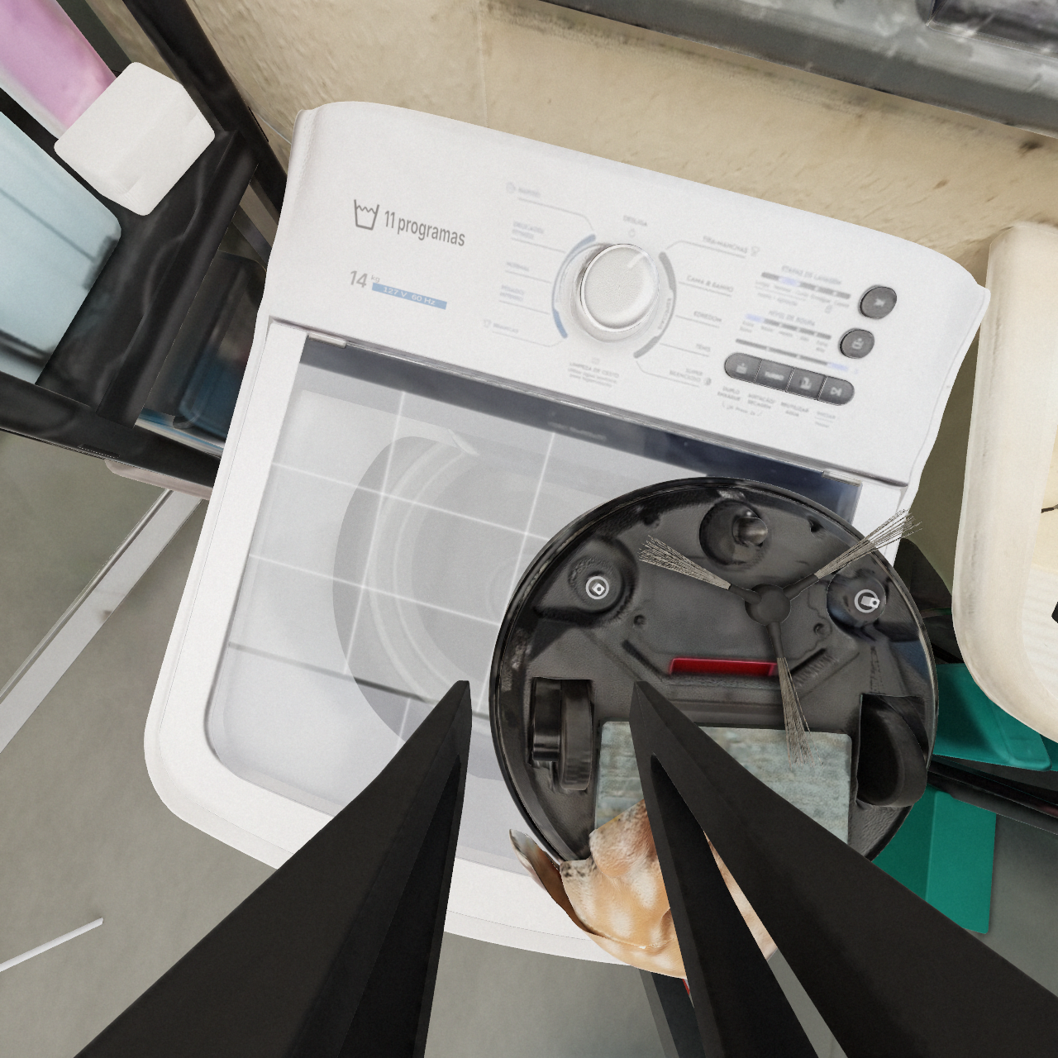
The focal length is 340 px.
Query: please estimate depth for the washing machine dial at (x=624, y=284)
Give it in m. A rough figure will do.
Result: 0.25 metres
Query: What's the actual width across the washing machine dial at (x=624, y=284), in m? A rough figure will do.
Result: 0.07 metres
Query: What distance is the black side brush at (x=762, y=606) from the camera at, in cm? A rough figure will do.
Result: 20 centimetres
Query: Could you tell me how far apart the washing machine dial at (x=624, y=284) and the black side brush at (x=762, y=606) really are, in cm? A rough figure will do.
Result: 24 centimetres
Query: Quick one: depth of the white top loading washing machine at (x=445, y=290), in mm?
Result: 279 millimetres
